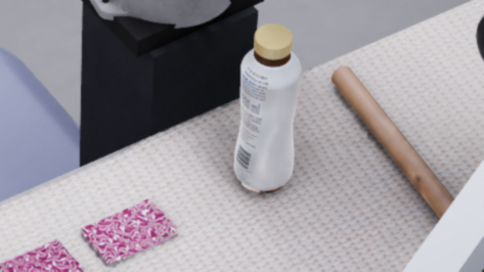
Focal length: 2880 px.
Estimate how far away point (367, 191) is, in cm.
297.3
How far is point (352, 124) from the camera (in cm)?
304.7
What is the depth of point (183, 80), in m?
3.176
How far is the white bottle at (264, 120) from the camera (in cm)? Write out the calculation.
Actual span ≈ 5.1 cm
Endpoints: (241, 119), (292, 123)
Apparent span = √((292 - 241)² + (123 - 119)²) = 51 px
Distance = focal length · actual span / apparent span = 2880 · 5.1 / 51 = 288.0 cm
